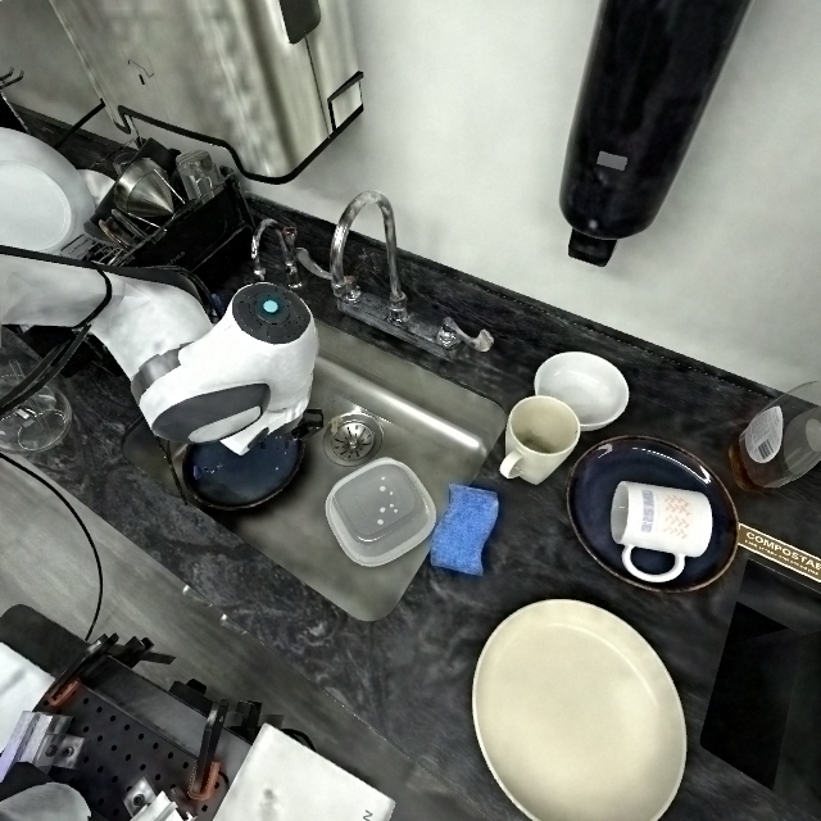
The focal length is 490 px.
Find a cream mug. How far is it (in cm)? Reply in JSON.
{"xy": [545, 429], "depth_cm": 71.0}
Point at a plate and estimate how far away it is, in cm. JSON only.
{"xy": [594, 748], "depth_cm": 53.1}
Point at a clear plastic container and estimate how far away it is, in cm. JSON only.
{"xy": [393, 522], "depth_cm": 78.1}
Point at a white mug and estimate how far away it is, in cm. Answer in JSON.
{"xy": [643, 512], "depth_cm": 59.1}
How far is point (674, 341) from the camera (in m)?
0.694
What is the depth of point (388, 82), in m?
0.636
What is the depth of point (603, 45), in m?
0.391
